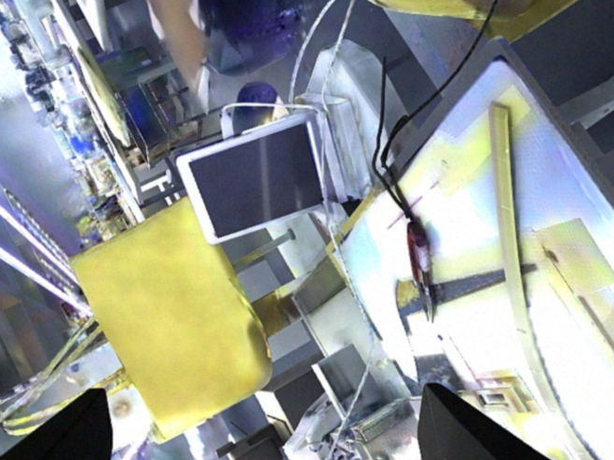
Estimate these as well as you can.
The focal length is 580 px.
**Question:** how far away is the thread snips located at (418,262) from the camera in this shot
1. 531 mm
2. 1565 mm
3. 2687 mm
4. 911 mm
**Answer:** 1. 531 mm

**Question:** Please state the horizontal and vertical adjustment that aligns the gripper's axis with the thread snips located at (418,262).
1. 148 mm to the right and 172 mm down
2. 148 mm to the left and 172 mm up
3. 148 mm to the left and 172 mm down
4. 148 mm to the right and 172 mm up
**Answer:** 1. 148 mm to the right and 172 mm down

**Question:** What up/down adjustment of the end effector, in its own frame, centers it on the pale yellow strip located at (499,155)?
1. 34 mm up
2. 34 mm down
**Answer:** 2. 34 mm down

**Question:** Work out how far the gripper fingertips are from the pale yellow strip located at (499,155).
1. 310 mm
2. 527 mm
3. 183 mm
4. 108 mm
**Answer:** 1. 310 mm

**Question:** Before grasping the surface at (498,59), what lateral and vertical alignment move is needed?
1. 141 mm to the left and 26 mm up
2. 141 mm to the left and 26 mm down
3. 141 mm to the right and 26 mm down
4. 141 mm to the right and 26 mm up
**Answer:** 4. 141 mm to the right and 26 mm up

